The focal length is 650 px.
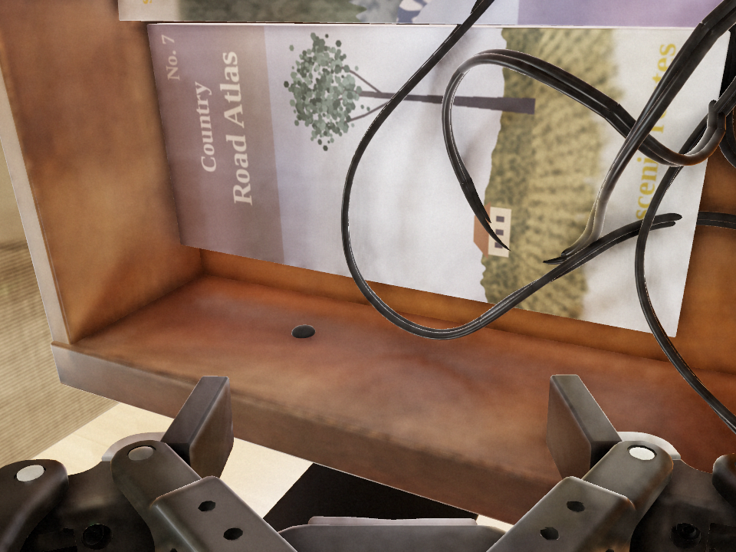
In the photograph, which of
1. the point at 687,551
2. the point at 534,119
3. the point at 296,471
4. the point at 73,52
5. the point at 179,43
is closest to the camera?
the point at 687,551

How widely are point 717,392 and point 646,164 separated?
0.082 m

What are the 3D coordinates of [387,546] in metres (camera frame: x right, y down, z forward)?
(0.003, 0.044, 0.107)

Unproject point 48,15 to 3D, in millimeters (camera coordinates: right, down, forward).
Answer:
(-115, -93, 238)

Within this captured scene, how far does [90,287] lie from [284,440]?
11.0 centimetres

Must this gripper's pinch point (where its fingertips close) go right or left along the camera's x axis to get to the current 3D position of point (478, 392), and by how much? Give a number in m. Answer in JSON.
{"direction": "right", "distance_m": 0.032}

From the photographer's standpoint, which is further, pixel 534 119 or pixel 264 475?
pixel 264 475

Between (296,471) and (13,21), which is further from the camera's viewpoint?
(296,471)

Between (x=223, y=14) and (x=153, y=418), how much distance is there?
102.1 cm

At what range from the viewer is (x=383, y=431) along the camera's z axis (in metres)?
0.207

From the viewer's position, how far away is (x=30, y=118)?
23.8 cm

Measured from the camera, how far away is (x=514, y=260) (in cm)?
23.4

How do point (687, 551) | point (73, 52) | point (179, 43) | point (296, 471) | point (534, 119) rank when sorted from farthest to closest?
1. point (296, 471)
2. point (179, 43)
3. point (73, 52)
4. point (534, 119)
5. point (687, 551)

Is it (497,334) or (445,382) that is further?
(497,334)

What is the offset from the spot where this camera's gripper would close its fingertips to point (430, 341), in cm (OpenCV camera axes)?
(1.8, -0.7, 6.9)

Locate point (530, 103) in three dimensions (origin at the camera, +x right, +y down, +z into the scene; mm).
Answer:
(53, -56, 211)

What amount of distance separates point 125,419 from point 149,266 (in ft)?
3.243

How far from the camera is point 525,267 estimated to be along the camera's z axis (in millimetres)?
233

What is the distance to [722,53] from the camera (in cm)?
18.2

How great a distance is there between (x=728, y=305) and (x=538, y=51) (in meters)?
0.108

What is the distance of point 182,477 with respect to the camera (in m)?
0.123

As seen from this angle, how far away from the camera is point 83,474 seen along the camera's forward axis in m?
0.134

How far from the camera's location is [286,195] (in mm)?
272

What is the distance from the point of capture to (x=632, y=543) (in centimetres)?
12.8

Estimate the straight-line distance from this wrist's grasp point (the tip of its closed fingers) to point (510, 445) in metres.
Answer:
0.042

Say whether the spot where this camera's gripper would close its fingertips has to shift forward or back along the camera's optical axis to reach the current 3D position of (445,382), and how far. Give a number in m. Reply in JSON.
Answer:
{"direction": "forward", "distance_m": 0.042}

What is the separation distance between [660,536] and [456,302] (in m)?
0.151
